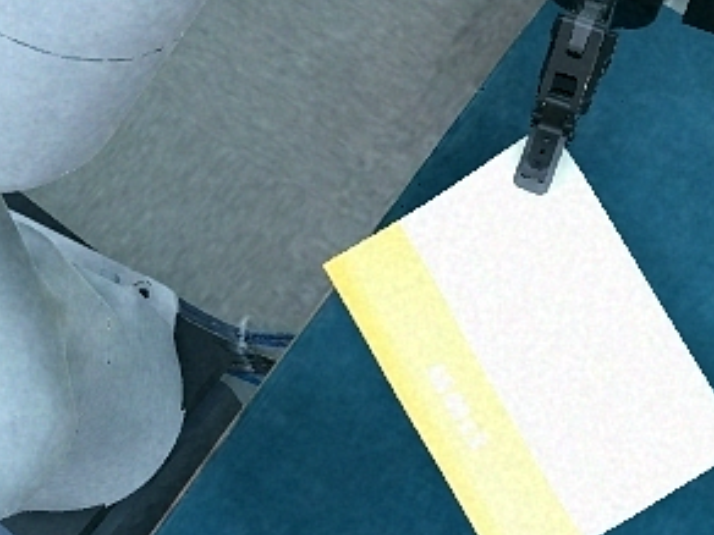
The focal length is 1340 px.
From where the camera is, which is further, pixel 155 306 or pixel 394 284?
pixel 155 306

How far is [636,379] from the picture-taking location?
764 millimetres

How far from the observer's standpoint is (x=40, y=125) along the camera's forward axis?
43.3 cm

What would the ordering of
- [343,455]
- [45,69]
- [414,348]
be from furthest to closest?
[343,455] > [414,348] > [45,69]

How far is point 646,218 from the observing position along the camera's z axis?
91.2 cm

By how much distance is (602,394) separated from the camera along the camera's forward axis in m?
0.764

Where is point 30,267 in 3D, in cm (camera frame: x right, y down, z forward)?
(-13.3, 0.0, 55.3)

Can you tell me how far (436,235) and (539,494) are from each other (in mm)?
160

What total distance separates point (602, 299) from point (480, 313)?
72 millimetres

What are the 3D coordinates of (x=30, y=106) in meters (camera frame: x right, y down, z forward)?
(-0.102, -0.050, 0.423)

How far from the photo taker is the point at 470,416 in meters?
0.767

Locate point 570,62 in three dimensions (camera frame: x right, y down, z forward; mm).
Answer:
(122, -117, 753)

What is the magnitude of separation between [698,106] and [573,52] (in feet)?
0.689

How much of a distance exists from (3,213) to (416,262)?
29.0 cm

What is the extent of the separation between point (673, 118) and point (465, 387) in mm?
288

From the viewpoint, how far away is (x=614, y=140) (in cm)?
93.1

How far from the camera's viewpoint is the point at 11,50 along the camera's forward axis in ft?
1.318

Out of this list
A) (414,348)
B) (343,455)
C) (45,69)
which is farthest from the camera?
(343,455)

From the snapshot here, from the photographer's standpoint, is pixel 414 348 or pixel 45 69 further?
pixel 414 348

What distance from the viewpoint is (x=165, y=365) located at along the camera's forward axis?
854mm

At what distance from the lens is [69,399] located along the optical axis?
538mm

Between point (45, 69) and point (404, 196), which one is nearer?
point (45, 69)

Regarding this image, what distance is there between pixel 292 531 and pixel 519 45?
0.376 meters
